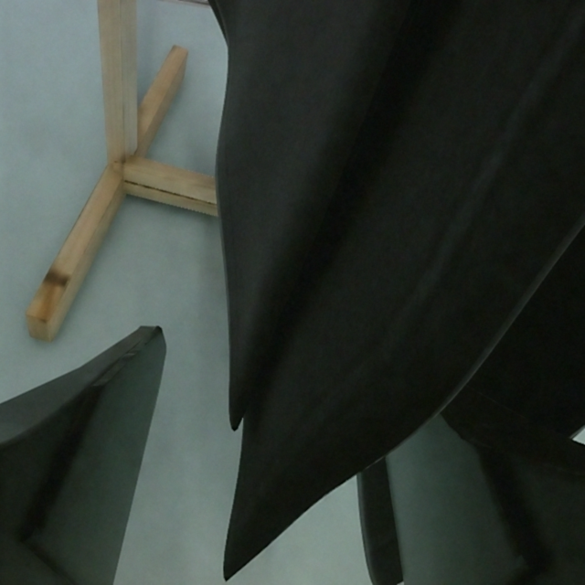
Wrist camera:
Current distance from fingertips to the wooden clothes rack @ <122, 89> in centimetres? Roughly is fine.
Around 22 cm
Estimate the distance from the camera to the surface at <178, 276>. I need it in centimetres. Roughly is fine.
Around 35 cm
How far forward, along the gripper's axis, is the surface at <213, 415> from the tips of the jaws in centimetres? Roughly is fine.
Around 5 cm
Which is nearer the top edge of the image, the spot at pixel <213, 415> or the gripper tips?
The gripper tips
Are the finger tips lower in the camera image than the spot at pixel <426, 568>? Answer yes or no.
No
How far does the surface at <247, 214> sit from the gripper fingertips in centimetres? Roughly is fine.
Around 3 cm
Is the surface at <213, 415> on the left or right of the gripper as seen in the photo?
Left
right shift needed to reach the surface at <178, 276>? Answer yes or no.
No
